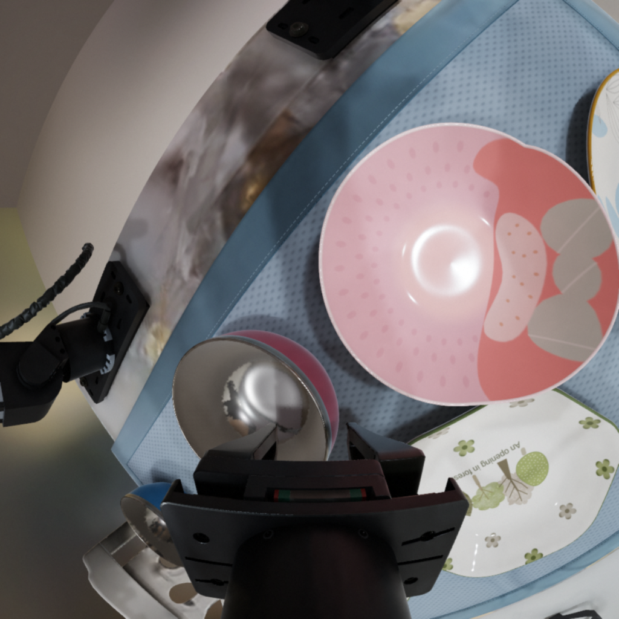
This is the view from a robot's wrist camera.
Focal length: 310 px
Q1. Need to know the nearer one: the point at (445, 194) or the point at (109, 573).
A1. point at (445, 194)

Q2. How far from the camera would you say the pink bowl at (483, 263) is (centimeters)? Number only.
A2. 17.2

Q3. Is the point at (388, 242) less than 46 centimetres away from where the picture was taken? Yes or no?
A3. Yes.

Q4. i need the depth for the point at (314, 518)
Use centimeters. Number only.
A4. 7.8

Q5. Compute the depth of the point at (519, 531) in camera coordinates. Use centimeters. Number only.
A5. 18.2

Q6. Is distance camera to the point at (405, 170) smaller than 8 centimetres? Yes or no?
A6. No.

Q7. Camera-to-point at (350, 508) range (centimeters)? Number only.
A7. 8.0

